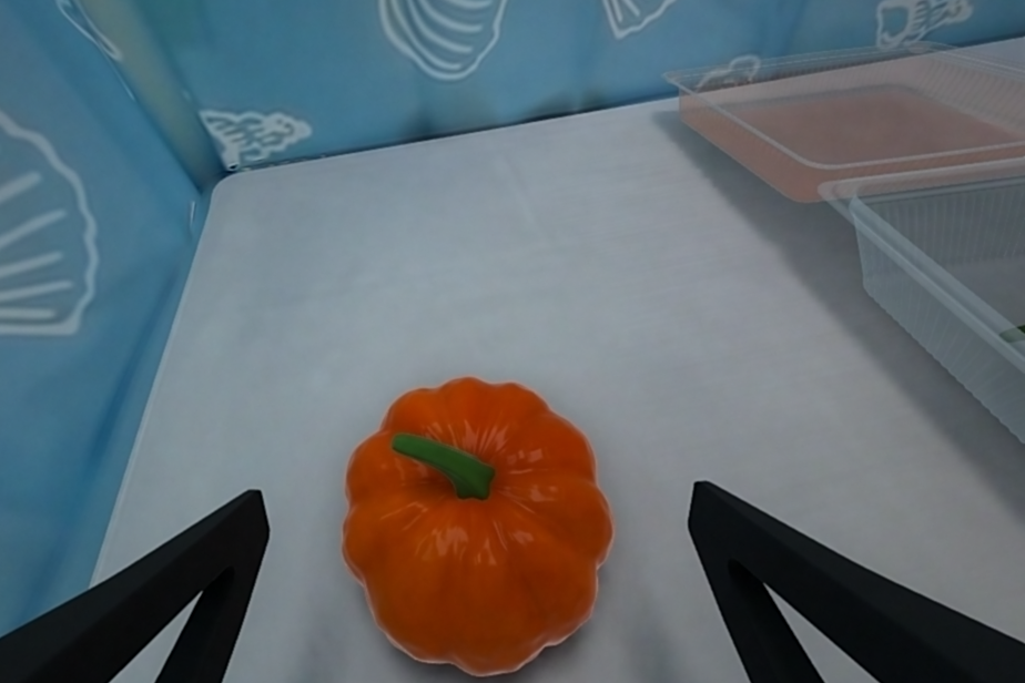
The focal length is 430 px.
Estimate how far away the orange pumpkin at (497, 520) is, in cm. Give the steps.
Physical span ≈ 7.9 cm
Edge pixels: (345, 565), (601, 490)
Span in the image = √((601 - 345)² + (565 - 490)²) = 267 px
Depth = focal length · physical span / span in the image = 430 · 7.9 / 267 = 12.7 cm
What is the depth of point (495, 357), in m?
0.222
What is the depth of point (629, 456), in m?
0.182
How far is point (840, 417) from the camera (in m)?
0.186
